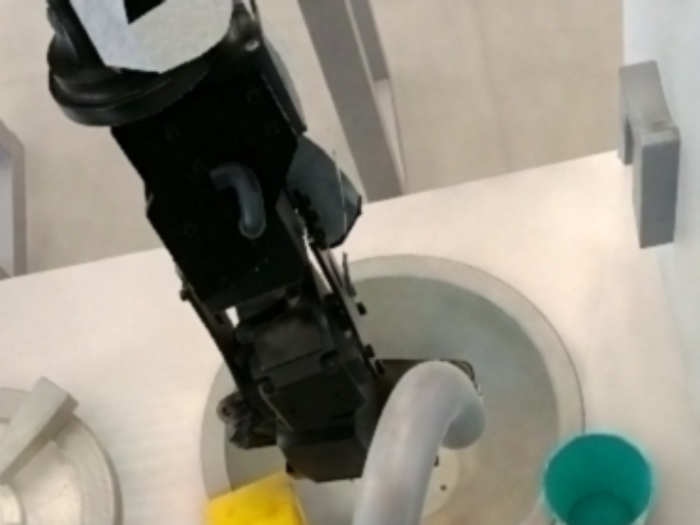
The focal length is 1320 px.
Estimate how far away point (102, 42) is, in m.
0.328
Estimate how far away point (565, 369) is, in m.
0.550
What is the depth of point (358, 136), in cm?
100.3
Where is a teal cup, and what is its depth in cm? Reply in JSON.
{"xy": [597, 467], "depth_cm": 50.8}
